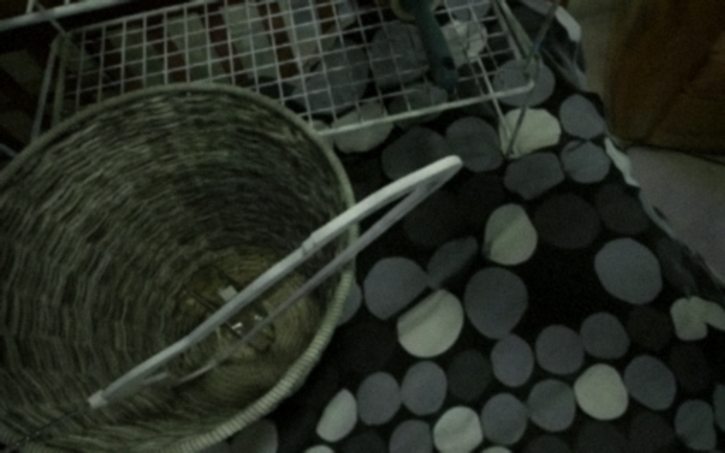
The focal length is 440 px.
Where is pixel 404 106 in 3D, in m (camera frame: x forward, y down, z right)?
(0.664, -0.180, 0.063)

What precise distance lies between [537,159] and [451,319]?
0.254 metres

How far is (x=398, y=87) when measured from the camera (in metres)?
0.670

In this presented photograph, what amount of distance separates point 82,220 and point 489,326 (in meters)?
0.424

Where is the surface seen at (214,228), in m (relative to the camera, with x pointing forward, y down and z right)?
(0.528, 0.003, -0.177)

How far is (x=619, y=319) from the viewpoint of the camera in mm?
493

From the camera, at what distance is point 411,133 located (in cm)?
63.1

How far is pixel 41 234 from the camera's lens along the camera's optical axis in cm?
35.6

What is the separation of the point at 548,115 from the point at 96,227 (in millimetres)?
602

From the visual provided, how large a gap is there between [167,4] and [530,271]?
0.688 m

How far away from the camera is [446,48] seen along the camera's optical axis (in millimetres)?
457

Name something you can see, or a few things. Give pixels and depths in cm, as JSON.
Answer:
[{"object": "wire shelf", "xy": [92, 4], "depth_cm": 30.1}, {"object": "lint roller", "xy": [434, 34], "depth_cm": 46.3}, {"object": "white clothes hanger", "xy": [439, 170], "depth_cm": 17.8}]

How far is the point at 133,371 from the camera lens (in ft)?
0.808

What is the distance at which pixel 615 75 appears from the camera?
5.047ft

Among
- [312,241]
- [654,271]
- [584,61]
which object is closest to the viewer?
[312,241]

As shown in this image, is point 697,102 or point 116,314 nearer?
point 116,314

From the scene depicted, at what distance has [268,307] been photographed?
0.550m

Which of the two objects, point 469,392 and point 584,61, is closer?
point 469,392
